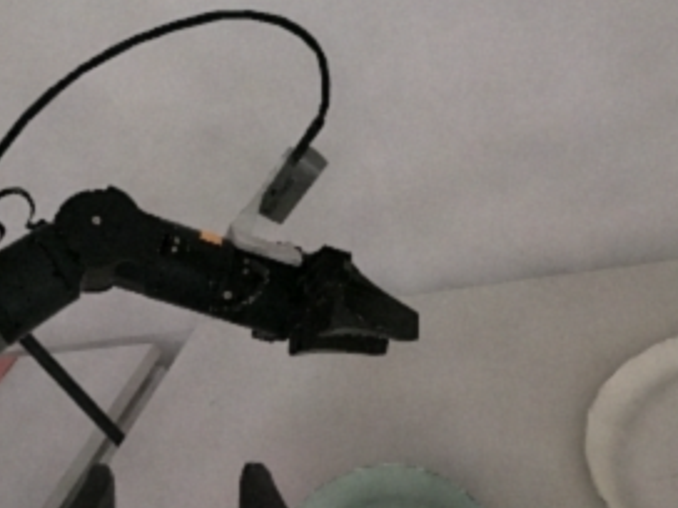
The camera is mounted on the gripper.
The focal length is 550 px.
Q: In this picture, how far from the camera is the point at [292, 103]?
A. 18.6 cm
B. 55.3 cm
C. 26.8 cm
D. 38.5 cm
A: B
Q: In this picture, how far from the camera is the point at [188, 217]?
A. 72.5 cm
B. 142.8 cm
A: A
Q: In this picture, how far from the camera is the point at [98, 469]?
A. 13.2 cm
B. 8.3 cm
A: A
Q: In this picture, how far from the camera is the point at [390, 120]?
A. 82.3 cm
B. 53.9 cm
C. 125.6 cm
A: B
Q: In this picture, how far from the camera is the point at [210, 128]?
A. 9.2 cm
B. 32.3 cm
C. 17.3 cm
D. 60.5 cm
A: D
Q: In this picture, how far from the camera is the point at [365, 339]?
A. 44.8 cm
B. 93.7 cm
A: A
